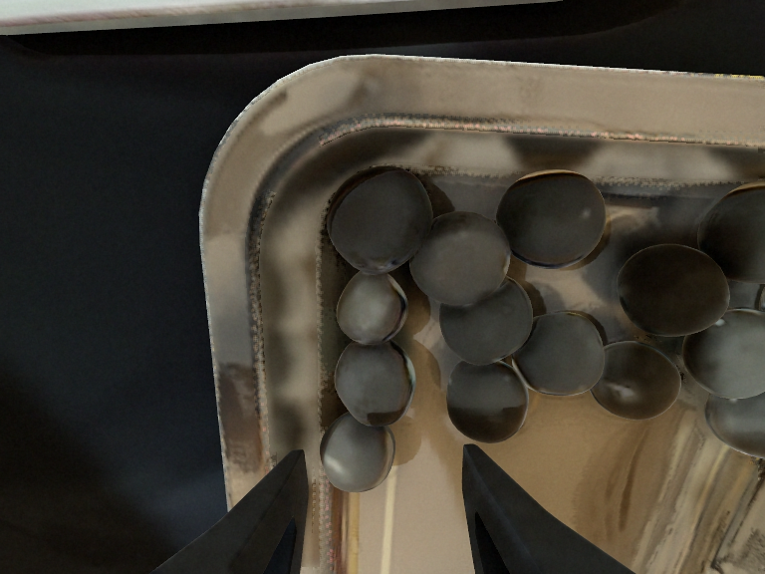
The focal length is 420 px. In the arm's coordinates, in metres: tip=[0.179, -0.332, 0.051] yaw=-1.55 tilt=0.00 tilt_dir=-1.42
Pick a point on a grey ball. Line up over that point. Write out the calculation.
Grey ball: pixel (369, 456)
Spot straight below the gripper: (383, 400)
Gap right in the picture ≈ -0.005 m
Gap up in the picture ≈ -0.024 m
Picture right, in the arm's axes = (cos(yaw), sin(yaw)) = (cos(-1.55), sin(-1.55)) = (0.021, -1.000)
Picture up, in the arm's axes = (-sin(yaw), cos(yaw)) = (1.000, 0.021)
Move = gap right × picture right + gap up × picture up = -0.005 × (0.021, -1.000) + (-0.024) × (1.000, 0.021) = (-0.024, 0.004) m
New position = tip + move = (0.179, -0.332) + (-0.024, 0.004) = (0.155, -0.328) m
Distance to move = √((-0.024)² + 0.004²) = 0.024 m
Lined up before the move (within 0.02 m)? 0.024 ≥ 0.02, so no
